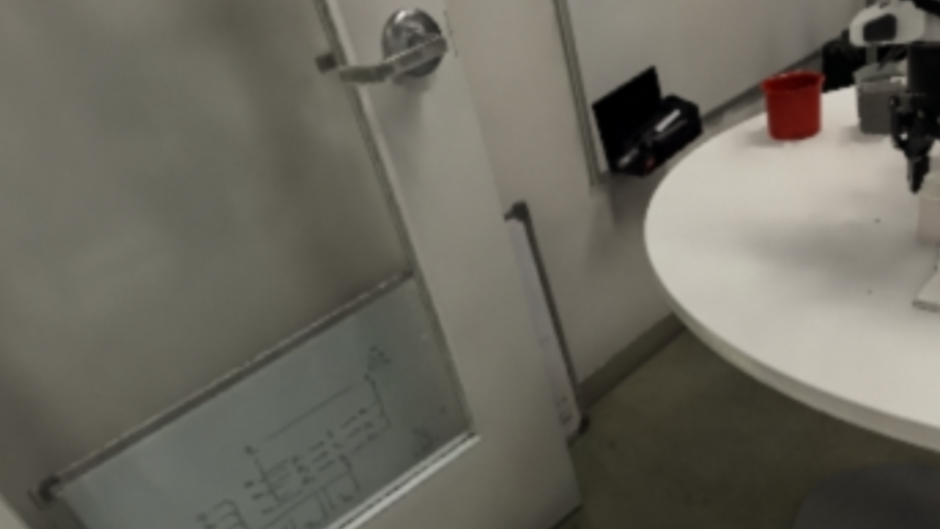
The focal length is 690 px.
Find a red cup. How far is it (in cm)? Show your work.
Location: (798, 108)
Edge pixels: (767, 109), (821, 103)
Size in pixels = sqrt((821 - 767)^2 + (109 - 103)^2) = 54 px
Physical size: about 7.7 cm
Distance = focal length * physical size / size in pixels = 690 * 7.7 / 54 = 98.4 cm
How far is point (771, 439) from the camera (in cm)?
148.1
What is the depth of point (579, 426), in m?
1.628
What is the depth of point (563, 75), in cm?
139.6
